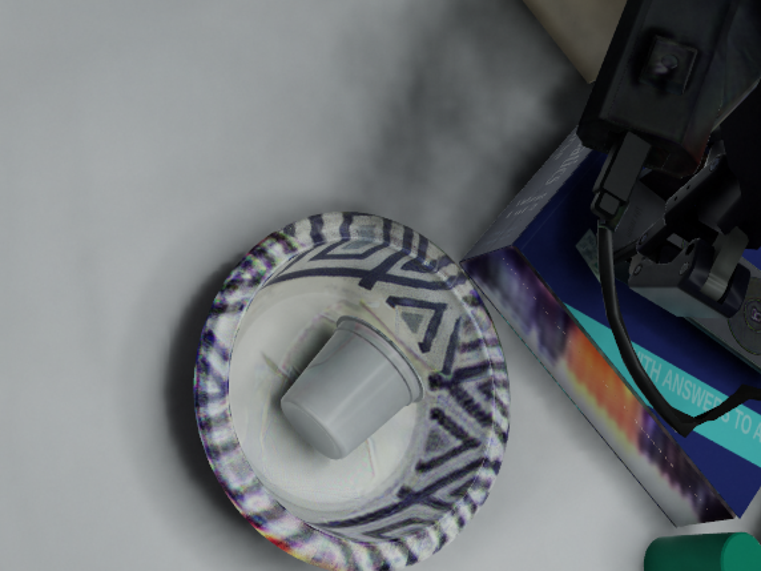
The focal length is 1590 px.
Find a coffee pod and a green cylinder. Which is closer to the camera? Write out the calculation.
Coffee pod: pixel (354, 374), depth ≈ 66.5 cm
Green cylinder: pixel (732, 553), depth ≈ 74.5 cm
Depths: 66.5 < 74.5
Closer: coffee pod
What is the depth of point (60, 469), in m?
0.627
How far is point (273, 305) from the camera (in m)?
0.695
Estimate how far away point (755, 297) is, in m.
0.774
